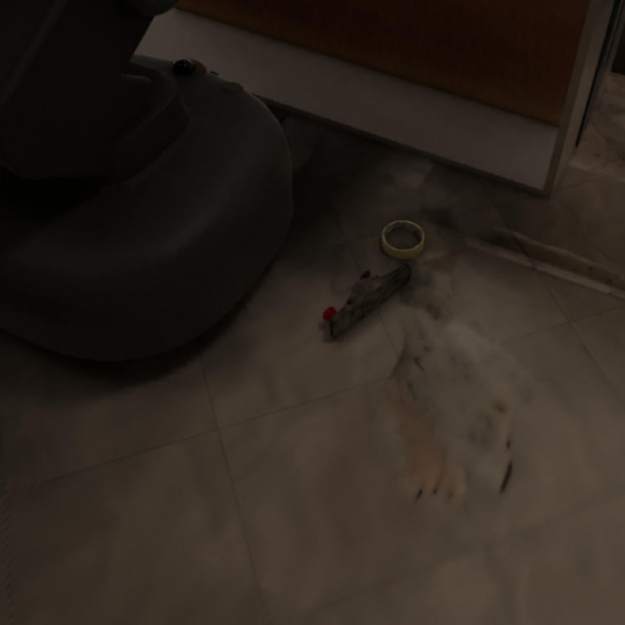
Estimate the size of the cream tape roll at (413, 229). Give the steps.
Actual span ≈ 8.1 cm
Edge pixels: (382, 239), (423, 239)
Span in the image = 423 - 382 = 41 px
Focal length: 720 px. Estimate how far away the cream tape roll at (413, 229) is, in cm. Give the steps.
Distance from the camera = focal length * actual span / span in the image = 720 * 8.1 / 41 = 142.2 cm
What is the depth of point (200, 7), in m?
1.851
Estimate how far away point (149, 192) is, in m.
1.105
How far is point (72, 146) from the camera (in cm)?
99.2
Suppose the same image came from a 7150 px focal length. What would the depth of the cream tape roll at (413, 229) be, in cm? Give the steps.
Distance from the camera = focal length * actual span / span in the image = 7150 * 8.1 / 41 = 1412.6 cm
